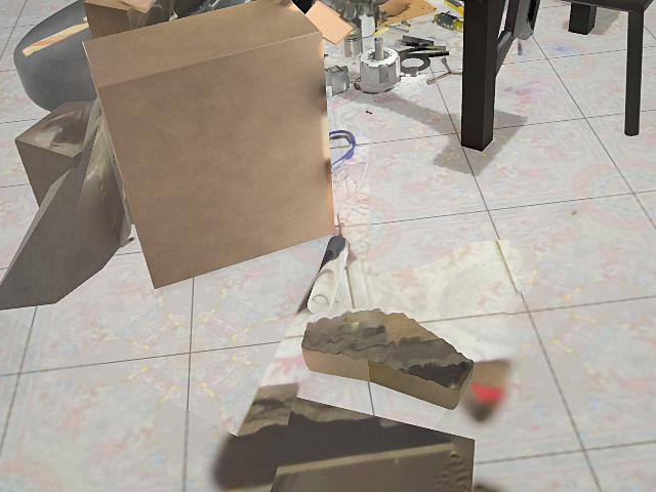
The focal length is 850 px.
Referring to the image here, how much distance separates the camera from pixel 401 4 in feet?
8.111

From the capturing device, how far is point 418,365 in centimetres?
131.2

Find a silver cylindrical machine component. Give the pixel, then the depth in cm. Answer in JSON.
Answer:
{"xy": [386, 64], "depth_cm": 205.9}

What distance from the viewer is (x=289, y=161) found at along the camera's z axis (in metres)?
1.525

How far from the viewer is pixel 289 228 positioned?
1620 millimetres

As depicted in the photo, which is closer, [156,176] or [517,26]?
[156,176]

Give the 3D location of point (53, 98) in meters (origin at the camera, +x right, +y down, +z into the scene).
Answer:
(-0.558, -0.299, 1.720)

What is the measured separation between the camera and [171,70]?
133.2 centimetres

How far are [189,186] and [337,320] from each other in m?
0.351

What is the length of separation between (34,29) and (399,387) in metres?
1.118

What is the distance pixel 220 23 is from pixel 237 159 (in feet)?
0.765

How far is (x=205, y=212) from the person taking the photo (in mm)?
1523

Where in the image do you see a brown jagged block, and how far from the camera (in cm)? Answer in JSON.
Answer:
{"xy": [388, 357], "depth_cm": 133.3}

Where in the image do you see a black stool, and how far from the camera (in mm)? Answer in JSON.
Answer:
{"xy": [631, 72], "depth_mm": 1781}

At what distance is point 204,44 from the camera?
1.388 metres

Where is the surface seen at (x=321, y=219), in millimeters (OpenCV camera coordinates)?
(-13, -51, 1638)

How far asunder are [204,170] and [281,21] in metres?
0.286

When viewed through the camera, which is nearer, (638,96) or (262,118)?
(262,118)

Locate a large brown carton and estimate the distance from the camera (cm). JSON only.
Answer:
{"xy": [206, 94], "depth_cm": 138.1}

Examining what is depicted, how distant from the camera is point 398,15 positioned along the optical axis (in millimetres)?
2415

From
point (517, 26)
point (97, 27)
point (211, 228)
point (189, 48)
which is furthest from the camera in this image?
point (517, 26)

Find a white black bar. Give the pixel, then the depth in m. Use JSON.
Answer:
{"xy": [322, 295], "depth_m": 1.480}
